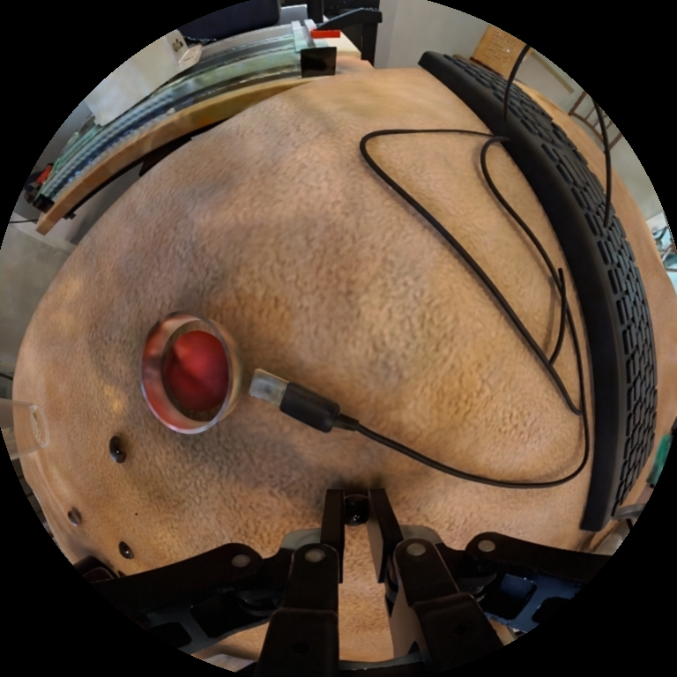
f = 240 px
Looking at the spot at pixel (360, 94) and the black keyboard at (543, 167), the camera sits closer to the black keyboard at (543, 167).
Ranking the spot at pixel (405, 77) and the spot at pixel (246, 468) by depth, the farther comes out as the spot at pixel (405, 77).
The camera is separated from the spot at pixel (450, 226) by 9.4cm.
